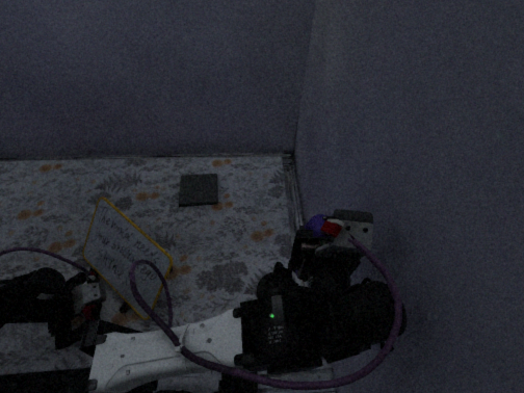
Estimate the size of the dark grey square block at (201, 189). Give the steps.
Real size ≈ 13.1 cm
Endpoints: (180, 191), (218, 188)
Size in the image = √((218 − 180)² + (191 − 188)²) = 38 px
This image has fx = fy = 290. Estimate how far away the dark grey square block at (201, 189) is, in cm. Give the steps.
Distance = focal length × real size / size in the image = 290 × 13.1 / 38 = 100.0 cm
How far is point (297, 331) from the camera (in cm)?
30.9
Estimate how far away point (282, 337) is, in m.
0.30
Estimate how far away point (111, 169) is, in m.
1.07
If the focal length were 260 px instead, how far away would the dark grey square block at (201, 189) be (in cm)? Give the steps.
Distance = focal length × real size / size in the image = 260 × 13.1 / 38 = 89.6 cm
